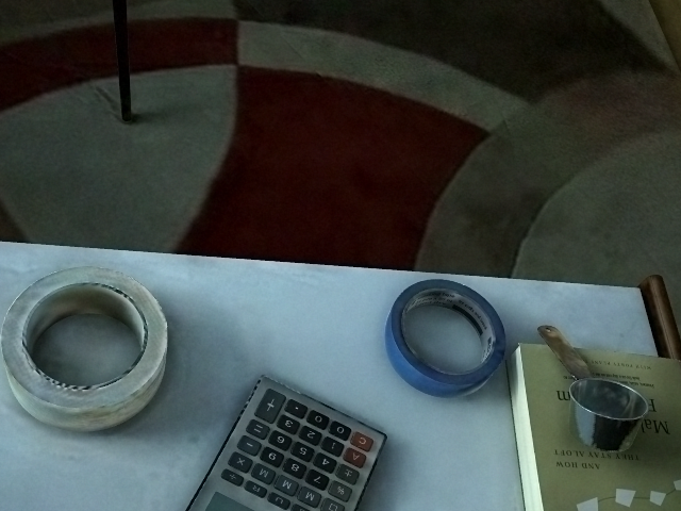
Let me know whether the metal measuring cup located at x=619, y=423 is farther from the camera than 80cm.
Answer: no
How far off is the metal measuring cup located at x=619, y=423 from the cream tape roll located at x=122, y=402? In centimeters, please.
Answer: 33.9cm
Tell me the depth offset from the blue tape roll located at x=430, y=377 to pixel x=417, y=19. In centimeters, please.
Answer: 86.8cm
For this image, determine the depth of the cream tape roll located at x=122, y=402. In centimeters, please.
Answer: 56.5cm
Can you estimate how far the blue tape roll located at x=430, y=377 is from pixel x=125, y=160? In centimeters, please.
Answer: 72.1cm
